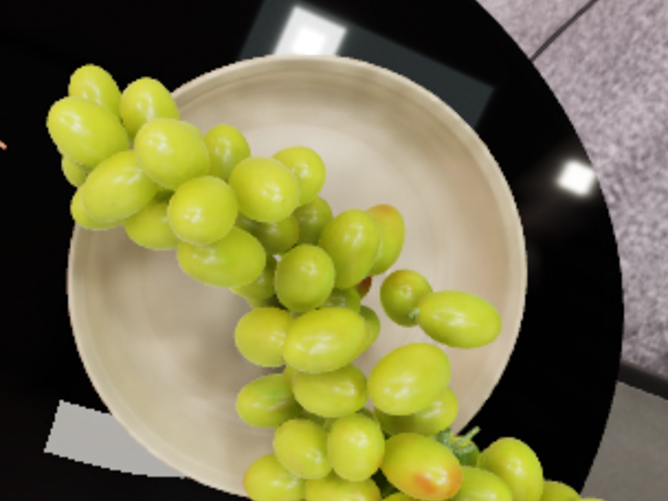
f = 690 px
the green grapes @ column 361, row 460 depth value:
0.249 m.
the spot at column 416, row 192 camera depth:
0.334 m.
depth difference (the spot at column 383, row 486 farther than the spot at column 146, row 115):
0.067 m.
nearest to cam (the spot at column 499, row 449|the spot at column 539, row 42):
The spot at column 499, row 449.
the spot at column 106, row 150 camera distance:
0.211 m.
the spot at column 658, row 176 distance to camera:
0.785 m.
